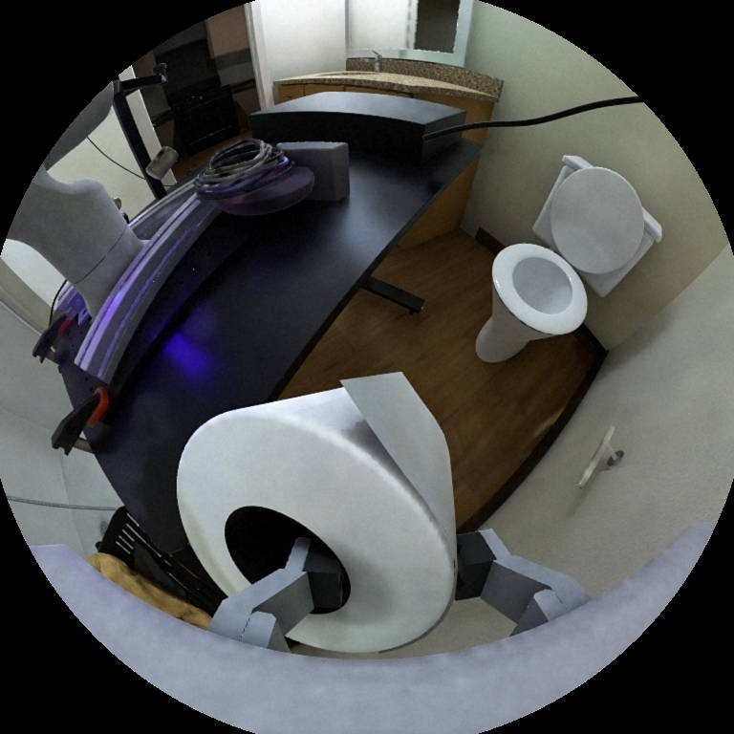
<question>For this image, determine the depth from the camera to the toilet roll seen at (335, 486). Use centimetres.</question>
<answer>It's roughly 5.9 cm from the lens.</answer>
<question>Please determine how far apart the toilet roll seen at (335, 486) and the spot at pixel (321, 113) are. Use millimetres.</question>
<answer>About 617 mm apart.</answer>
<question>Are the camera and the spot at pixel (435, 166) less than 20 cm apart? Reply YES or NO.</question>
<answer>NO</answer>
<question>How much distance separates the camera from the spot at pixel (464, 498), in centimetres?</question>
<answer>Around 82.7 cm.</answer>
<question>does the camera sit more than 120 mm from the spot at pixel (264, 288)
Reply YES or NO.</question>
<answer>YES</answer>
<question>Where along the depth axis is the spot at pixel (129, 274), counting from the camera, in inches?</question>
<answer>Its depth is about 8.1 in.</answer>
